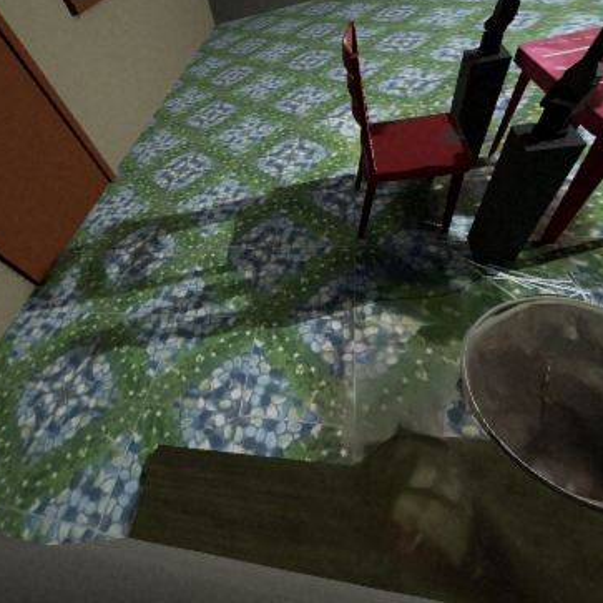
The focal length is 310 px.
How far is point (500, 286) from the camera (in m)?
1.178
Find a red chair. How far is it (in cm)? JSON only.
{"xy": [424, 140], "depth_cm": 124.4}
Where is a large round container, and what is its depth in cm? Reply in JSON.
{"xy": [570, 377], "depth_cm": 82.8}
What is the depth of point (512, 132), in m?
0.949
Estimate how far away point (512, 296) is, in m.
1.145
